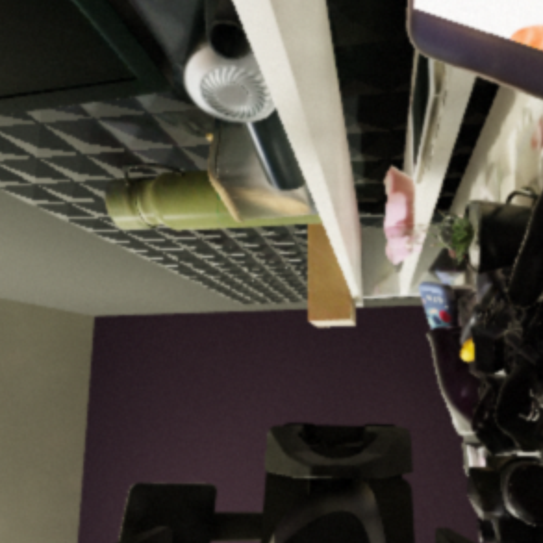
1. In this picture, how far from the camera is pixel (x=197, y=99)?
It's 26.2 centimetres away.
2. How far is pixel (x=86, y=84) located from pixel (x=41, y=204)?
Roughly 74.7 centimetres in a straight line.
3. Check if pixel (x=28, y=0) is closer to camera than pixel (x=89, y=97). True or false?
true
4. Looking at this photo, what's the depth of pixel (x=41, y=204)?
Estimated at 98.7 centimetres.
5. closest to cam between pixel (x=86, y=84) and pixel (x=477, y=95)?
Pixel (x=86, y=84) is nearer the lens.
6. What's the depth of pixel (x=445, y=228) in this frame?
Its depth is about 39.6 centimetres.
